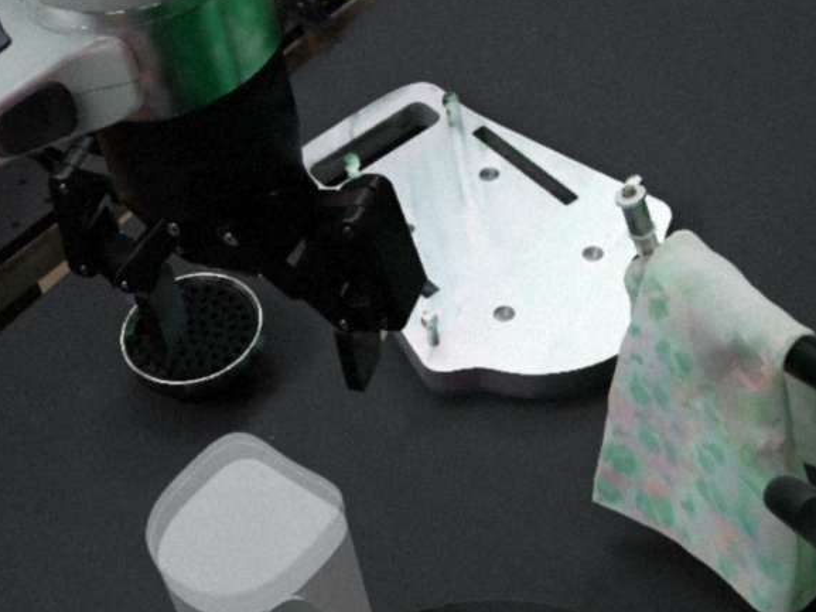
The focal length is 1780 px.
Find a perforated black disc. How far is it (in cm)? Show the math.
Location: (251, 311)
Edges: (138, 369), (248, 294)
Apparent span = √((248 - 138)² + (369 - 294)²) = 133 px
Real span ≈ 8.4 cm
Distance = focal length · real span / apparent span = 1780 · 8.4 / 133 = 112.4 cm
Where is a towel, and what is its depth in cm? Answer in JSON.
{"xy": [676, 379], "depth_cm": 87.8}
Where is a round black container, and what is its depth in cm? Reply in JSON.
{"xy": [201, 390], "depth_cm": 107.2}
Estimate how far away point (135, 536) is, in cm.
104.8
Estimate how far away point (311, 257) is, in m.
0.69
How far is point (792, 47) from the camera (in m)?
1.21
